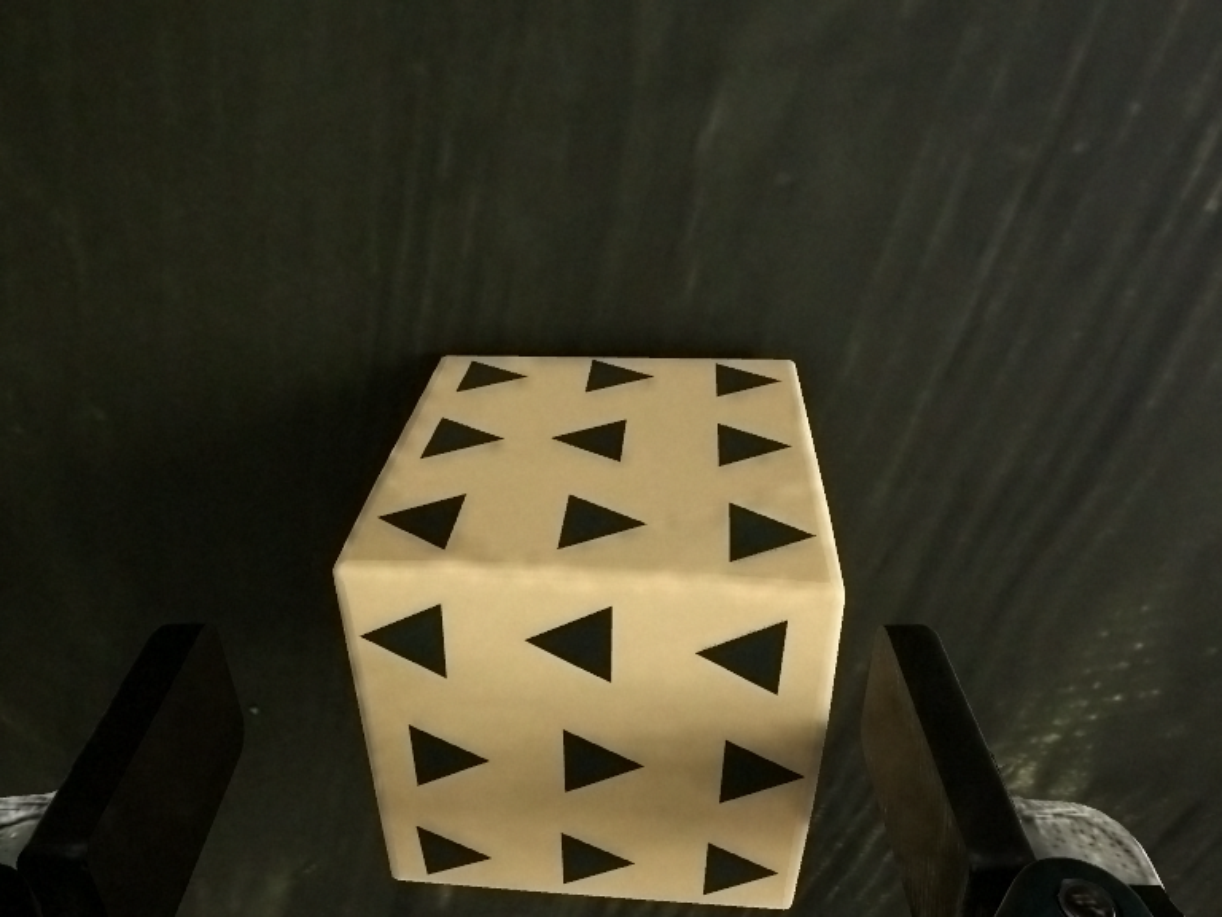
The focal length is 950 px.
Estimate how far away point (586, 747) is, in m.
0.114
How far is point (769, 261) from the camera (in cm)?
14.6
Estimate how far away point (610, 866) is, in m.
0.126
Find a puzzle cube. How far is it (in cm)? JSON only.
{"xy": [678, 589], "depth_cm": 10.2}
